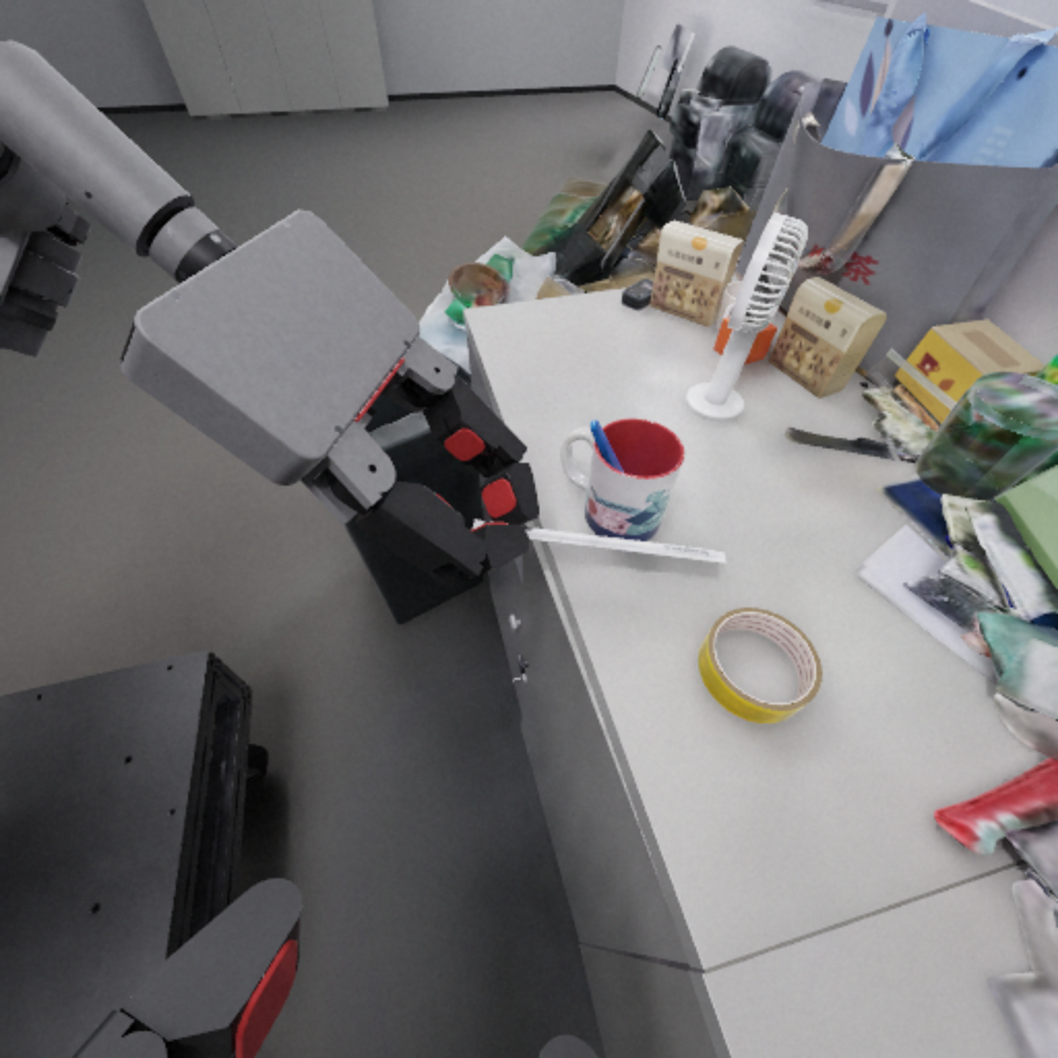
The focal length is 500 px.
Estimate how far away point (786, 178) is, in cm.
65.2
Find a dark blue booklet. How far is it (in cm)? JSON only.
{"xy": [914, 499], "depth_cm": 53.5}
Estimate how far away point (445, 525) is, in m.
0.358
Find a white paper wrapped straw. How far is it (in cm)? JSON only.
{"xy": [678, 548], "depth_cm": 42.9}
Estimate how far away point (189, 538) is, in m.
1.546
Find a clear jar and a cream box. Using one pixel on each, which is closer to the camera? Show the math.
Clear jar: pixel (997, 430), depth ≈ 46.5 cm
Cream box: pixel (687, 271), depth ≈ 71.7 cm
Depths: 46.5 < 71.7
Closer: clear jar
